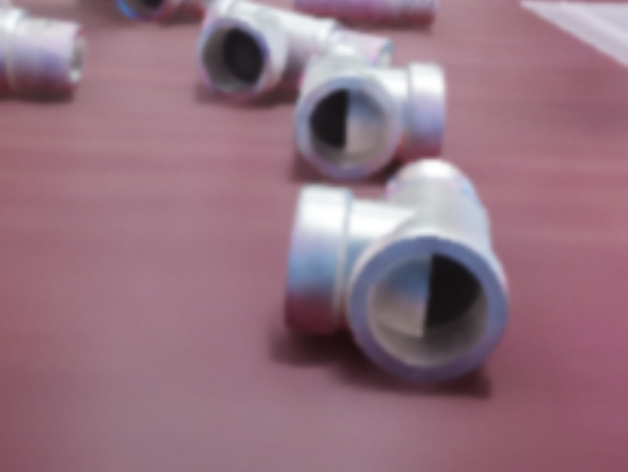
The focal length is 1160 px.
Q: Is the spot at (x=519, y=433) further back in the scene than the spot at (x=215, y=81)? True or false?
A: False
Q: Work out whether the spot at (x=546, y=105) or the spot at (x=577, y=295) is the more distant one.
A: The spot at (x=546, y=105)
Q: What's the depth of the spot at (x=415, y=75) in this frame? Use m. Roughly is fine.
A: 0.27 m
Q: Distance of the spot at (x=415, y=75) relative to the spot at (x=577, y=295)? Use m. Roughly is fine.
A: 0.08 m
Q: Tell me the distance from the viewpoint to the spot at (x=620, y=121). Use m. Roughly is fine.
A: 0.34 m
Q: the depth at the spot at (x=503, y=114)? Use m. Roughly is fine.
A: 0.33 m
